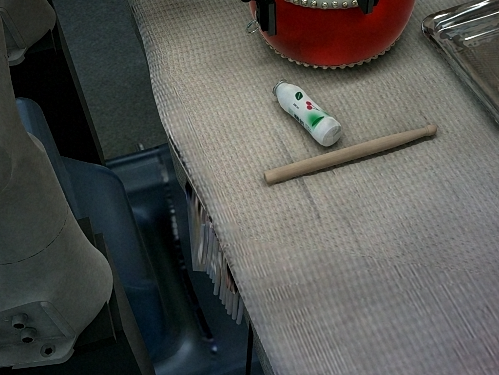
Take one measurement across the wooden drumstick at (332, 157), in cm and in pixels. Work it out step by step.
Physical size: about 23.5 cm
Opposite edges: (264, 178), (437, 127)
Size in pixels = sqrt((437 - 264)^2 + (178 - 127)^2) = 180 px
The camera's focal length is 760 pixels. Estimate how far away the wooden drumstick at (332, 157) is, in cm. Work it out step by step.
Depth = focal length * physical size / size in pixels = 760 * 23.5 / 180 = 99.2 cm
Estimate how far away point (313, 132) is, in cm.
98.3
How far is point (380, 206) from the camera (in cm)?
93.0
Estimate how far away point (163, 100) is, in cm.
106.8
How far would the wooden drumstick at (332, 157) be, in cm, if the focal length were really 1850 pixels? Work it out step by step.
Depth = focal length * physical size / size in pixels = 1850 * 23.5 / 180 = 241.5 cm
